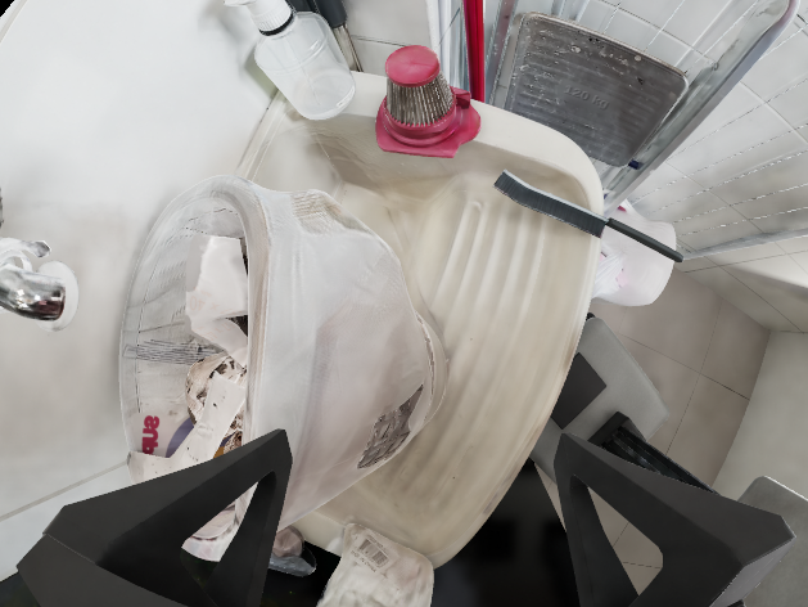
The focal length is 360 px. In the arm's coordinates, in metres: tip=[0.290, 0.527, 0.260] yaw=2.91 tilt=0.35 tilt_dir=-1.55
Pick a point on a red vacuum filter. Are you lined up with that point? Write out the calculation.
Red vacuum filter: pixel (404, 125)
Spot straight below the gripper: (447, 351)
Offset right in the picture ≈ -0.040 m
Offset up in the picture ≈ 0.231 m
Picture right, in the arm's axes = (cos(yaw), sin(yaw)) = (cos(2.91), sin(2.91)) = (-0.973, 0.230)
Picture up, in the arm's axes = (-sin(yaw), cos(yaw)) = (-0.230, -0.973)
Move = offset right × picture right + offset up × picture up = -0.040 × (-0.973, 0.230) + 0.231 × (-0.230, -0.973) = (-0.014, -0.234) m
New position = tip + move = (0.290, 0.527) + (-0.014, -0.234) = (0.276, 0.293) m
Length of the move = √((-0.014)² + (-0.234)²) = 0.234 m
Lined up (within 0.02 m)? 0.234 ≥ 0.02, so no
